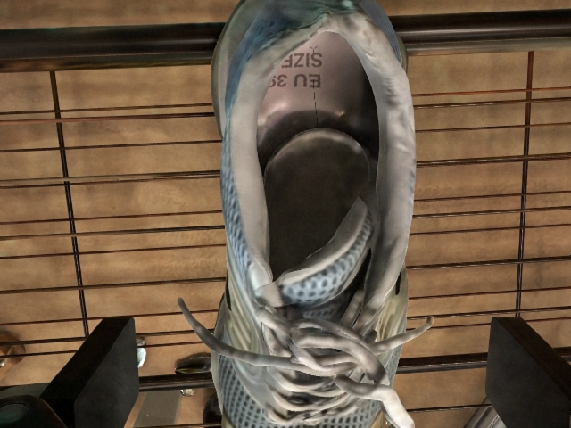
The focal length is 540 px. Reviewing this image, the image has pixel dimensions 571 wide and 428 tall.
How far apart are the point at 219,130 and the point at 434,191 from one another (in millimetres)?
405

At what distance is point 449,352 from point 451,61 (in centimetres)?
34.4

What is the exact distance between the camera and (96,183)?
1.481ft

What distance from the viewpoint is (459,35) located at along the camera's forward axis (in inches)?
10.73

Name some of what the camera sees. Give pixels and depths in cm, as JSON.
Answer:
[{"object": "shoe rack", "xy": [202, 36], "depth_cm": 26.4}, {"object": "sneaker", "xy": [293, 304], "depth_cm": 19.2}]

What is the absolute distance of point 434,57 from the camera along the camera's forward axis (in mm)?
584

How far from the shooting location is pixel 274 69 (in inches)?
6.84

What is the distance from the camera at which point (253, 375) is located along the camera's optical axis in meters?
0.243

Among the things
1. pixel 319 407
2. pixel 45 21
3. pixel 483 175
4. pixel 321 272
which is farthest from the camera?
pixel 483 175

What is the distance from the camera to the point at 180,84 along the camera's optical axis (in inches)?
22.67

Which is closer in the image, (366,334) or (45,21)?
(366,334)

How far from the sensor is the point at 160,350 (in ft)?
2.107

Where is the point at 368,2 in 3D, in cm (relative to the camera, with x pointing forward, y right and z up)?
(19.2, 2.9, 7.5)

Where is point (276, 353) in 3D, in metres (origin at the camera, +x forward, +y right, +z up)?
(0.200, -0.003, -0.052)

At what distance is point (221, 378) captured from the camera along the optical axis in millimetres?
276

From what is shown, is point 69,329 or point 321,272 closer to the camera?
point 321,272

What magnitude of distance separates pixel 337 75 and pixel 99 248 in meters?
0.444

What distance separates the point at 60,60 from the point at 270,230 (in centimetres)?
27.0
